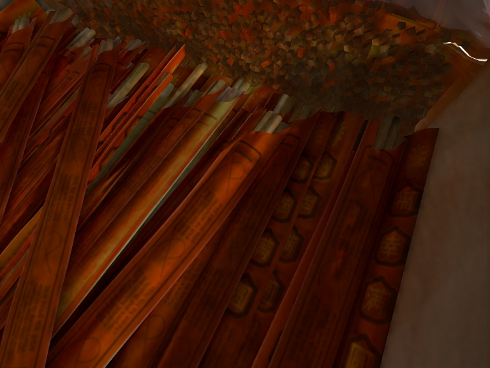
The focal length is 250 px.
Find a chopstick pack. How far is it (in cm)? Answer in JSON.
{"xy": [384, 148], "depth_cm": 14.6}
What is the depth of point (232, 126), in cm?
16.9
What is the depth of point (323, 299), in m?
0.12
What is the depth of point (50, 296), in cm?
11.6
